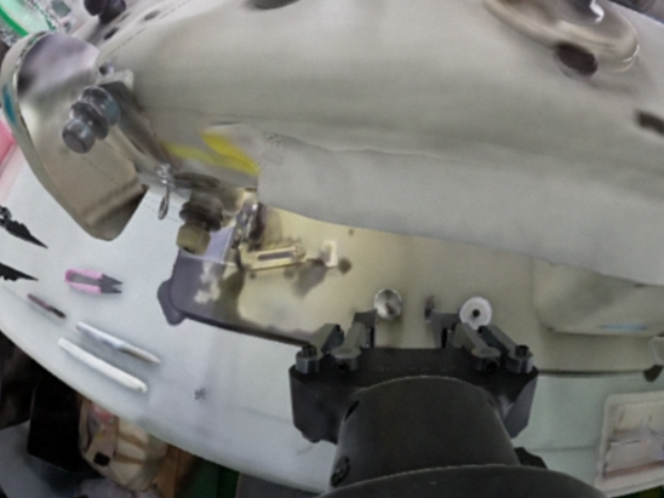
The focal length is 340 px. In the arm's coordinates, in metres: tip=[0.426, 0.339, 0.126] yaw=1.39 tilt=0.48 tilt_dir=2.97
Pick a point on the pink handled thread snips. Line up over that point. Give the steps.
Pink handled thread snips: pixel (99, 291)
Spot straight below the gripper: (401, 321)
Error right in the image ≈ -0.311 m
Error up in the image ≈ 0.002 m
Image right, in the arm's axes = (cos(yaw), sin(yaw)) = (cos(1.39), sin(1.39)) = (0.180, 0.984)
Image up, in the arm's axes = (-sin(yaw), cos(yaw)) = (-0.984, 0.180)
Move = error right × image right + error up × image up = -0.311 × (0.180, 0.984) + 0.002 × (-0.984, 0.180) = (-0.058, -0.306) m
Target = tip + move = (0.426, 0.339) + (-0.058, -0.306) = (0.368, 0.033) m
Distance to move = √((-0.058)² + (-0.306)²) = 0.311 m
Lined up before the move (within 0.02 m)? 0.311 ≥ 0.02, so no
